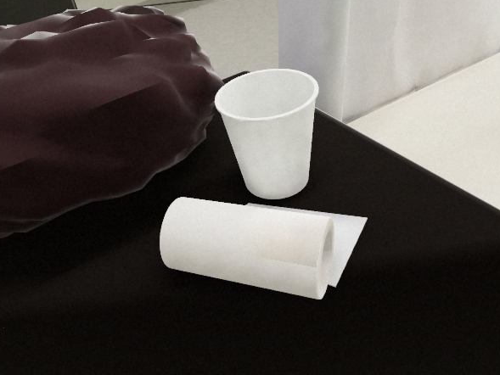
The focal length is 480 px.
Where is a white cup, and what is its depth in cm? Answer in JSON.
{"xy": [276, 148], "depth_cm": 33.9}
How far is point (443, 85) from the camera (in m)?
0.662
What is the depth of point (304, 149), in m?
0.353
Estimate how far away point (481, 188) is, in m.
0.493
